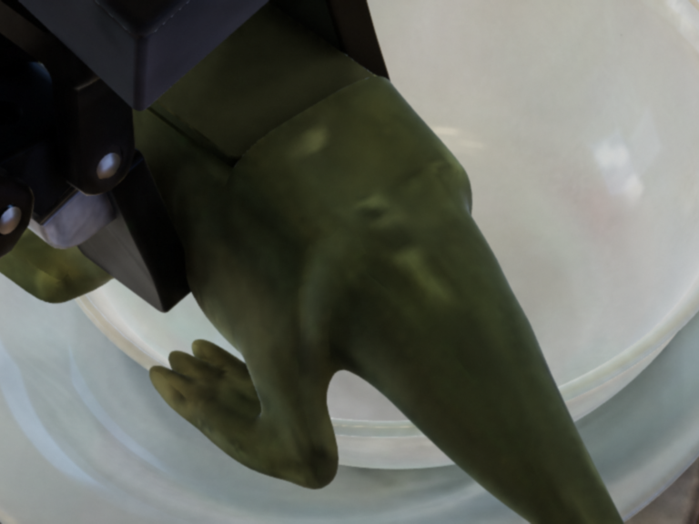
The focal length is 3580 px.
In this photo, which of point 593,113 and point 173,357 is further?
point 593,113

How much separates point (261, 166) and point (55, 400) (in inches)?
6.33

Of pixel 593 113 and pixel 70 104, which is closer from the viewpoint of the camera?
pixel 70 104

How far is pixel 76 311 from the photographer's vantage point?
70.8 cm

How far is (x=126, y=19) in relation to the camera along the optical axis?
0.366 metres

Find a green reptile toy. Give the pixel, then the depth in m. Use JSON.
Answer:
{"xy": [409, 287], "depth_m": 0.535}

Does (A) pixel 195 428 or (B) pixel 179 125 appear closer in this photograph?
(B) pixel 179 125

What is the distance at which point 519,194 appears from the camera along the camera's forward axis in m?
0.718

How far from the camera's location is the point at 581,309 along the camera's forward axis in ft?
2.285

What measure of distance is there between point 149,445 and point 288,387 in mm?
141

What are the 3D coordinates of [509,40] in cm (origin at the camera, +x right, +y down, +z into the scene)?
(3.2, -4.5, 72.2)

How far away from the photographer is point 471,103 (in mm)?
727

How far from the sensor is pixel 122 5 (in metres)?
0.366

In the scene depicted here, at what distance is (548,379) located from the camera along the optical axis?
1.771ft

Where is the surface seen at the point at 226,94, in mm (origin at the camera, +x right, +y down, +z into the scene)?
(-19, -26, 550)

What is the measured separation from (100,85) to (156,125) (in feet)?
0.123

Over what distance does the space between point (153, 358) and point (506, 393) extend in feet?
0.399

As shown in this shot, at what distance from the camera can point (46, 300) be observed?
589mm
